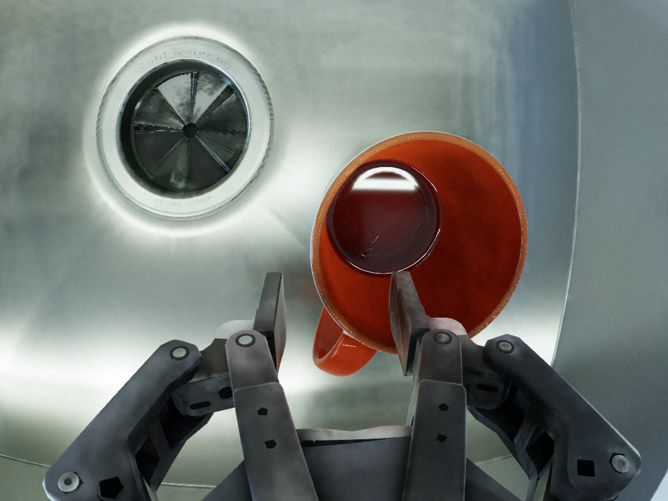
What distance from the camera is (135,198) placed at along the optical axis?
0.233 m

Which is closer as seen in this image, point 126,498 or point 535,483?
point 126,498

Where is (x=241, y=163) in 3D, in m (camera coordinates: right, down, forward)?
(-0.058, -0.054, 0.237)

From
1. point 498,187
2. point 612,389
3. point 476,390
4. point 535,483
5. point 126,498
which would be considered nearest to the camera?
point 126,498

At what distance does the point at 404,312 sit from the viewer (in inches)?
5.07

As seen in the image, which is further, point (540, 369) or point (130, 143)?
point (130, 143)

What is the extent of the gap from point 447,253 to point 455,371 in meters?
0.121

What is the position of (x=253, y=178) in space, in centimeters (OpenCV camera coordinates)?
(-5.0, -4.5, 24.0)

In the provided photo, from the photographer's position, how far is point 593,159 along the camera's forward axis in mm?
239

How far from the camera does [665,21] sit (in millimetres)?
147

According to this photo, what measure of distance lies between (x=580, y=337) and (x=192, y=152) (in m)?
0.318

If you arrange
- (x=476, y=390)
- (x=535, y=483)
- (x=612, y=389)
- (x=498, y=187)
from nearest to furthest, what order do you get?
(x=535, y=483)
(x=476, y=390)
(x=498, y=187)
(x=612, y=389)

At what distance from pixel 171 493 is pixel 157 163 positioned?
264mm

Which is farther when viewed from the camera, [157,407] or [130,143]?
[130,143]

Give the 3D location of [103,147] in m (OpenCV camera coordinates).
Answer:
(-0.150, -0.067, 0.222)

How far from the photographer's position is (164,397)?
9.0 cm

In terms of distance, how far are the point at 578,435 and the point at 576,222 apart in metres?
0.237

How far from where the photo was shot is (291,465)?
0.069 metres

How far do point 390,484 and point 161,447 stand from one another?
6.0 centimetres

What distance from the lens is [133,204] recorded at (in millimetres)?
233

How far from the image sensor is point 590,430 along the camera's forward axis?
76 millimetres

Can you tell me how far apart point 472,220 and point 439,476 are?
5.64 inches

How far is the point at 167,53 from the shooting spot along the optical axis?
8.44 inches
